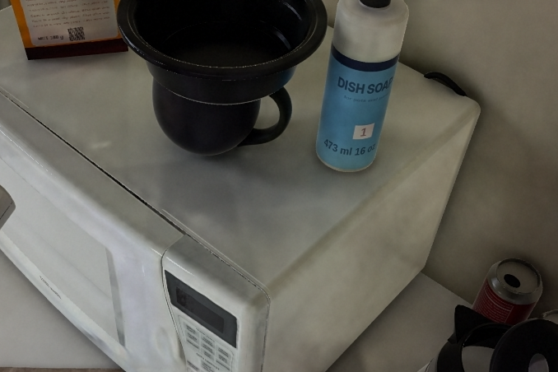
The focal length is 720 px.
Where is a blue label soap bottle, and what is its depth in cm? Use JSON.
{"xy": [365, 27], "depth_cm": 58.8}
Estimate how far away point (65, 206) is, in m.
0.715
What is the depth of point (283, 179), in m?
0.700
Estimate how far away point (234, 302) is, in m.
0.605
